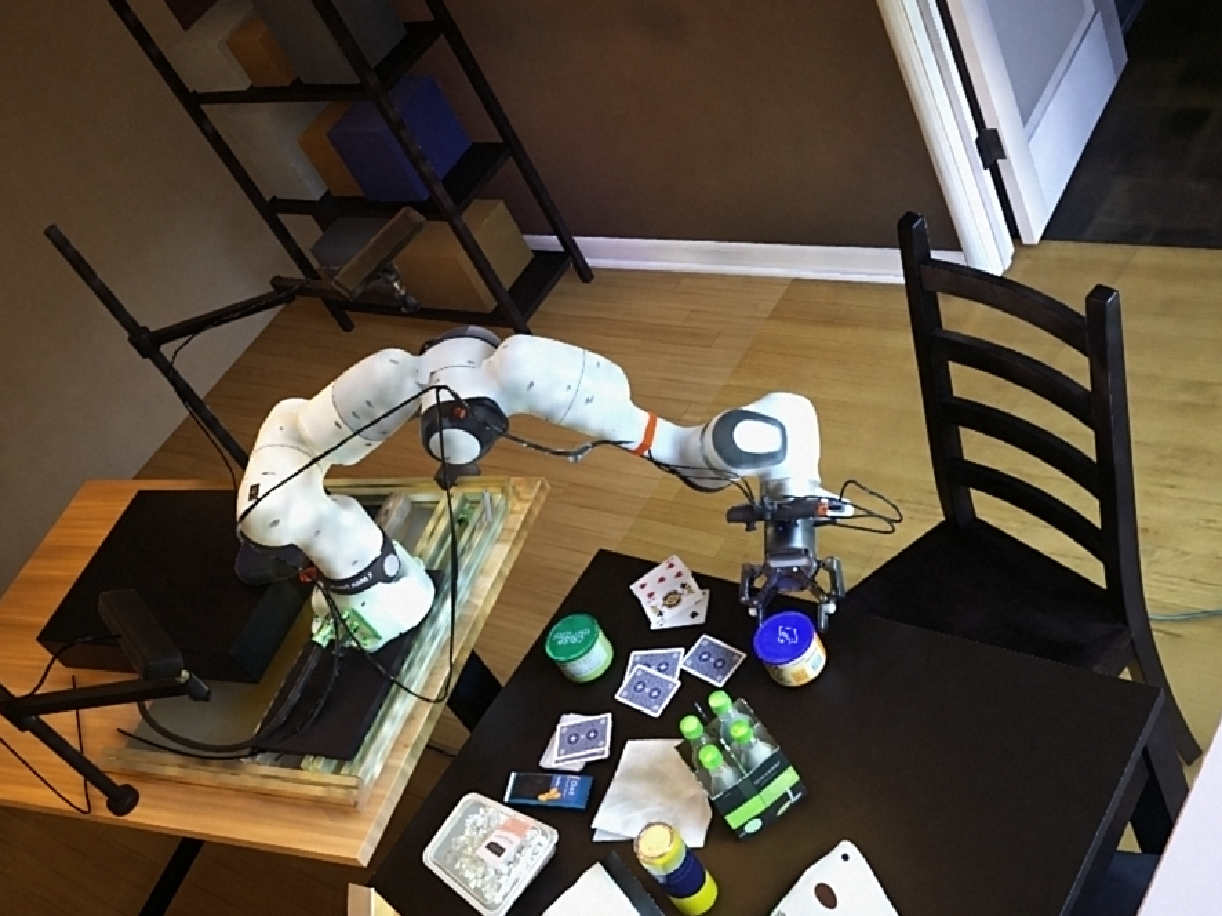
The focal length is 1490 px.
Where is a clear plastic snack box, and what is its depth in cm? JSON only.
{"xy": [506, 855], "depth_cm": 201.1}
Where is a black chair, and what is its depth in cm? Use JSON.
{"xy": [1073, 622], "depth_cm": 234.0}
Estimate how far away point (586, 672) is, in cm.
225.7
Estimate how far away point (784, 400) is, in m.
2.15
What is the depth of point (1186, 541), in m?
2.91
